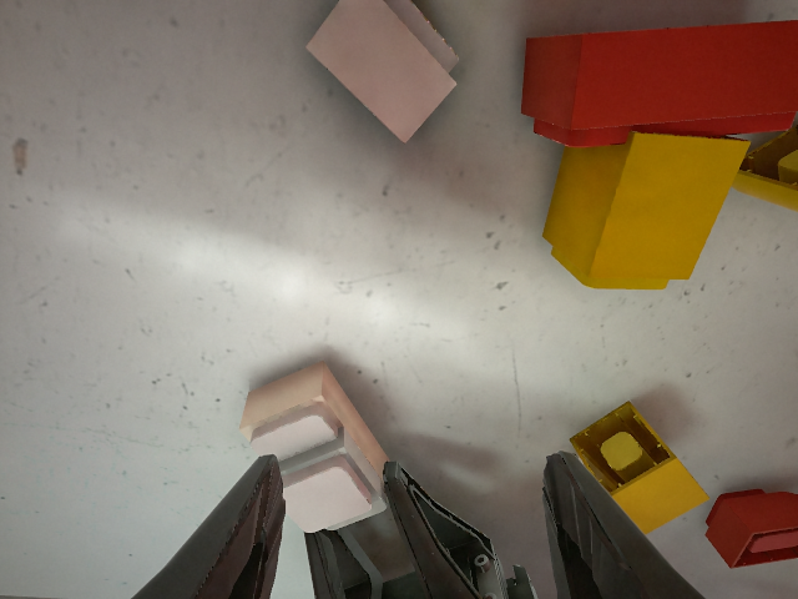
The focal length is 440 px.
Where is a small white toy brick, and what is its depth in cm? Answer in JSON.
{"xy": [412, 55], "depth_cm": 10.3}
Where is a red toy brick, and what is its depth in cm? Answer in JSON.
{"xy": [741, 59], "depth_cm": 9.7}
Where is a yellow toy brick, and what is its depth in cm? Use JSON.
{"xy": [652, 227], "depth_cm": 11.6}
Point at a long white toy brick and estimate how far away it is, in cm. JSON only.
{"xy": [284, 412], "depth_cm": 14.7}
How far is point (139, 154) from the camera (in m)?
0.120
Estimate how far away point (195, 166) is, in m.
0.124
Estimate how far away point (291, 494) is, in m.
0.146
